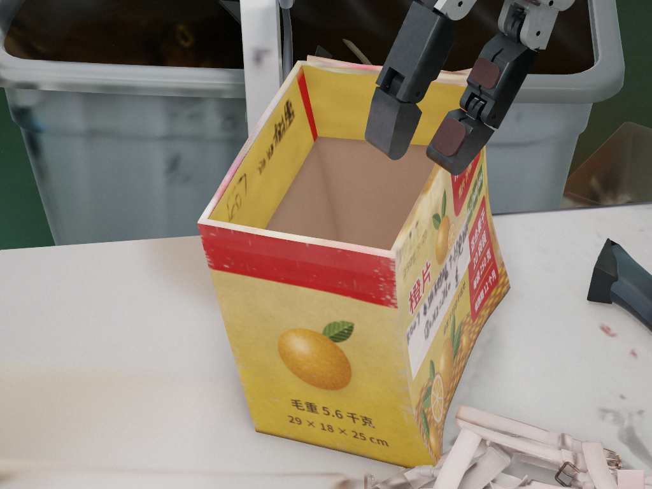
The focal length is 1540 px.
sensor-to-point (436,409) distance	150 centimetres
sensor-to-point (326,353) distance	142 centimetres
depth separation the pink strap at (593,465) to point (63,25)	99 centimetres
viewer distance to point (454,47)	237 centimetres
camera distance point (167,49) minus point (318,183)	71 centimetres
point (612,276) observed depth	163 centimetres
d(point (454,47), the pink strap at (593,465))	107 centimetres
